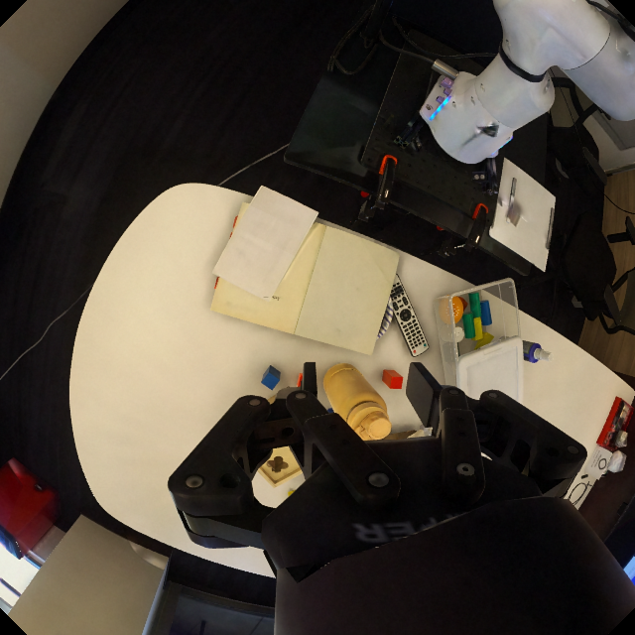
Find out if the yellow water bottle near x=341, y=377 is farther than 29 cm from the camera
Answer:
Yes
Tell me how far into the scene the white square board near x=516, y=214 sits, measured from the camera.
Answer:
Approx. 54.0 cm
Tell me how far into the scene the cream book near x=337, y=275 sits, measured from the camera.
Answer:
Approx. 61.8 cm
